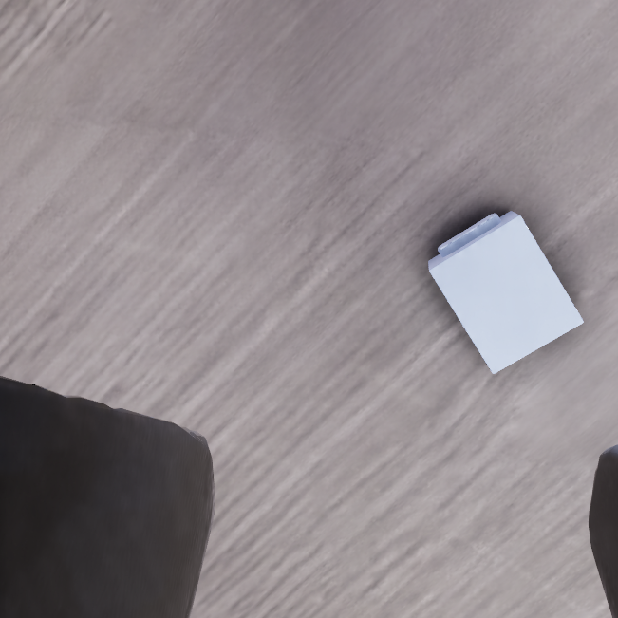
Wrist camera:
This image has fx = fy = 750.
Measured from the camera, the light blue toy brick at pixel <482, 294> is 0.144 m away.
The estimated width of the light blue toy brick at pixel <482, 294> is 0.020 m.
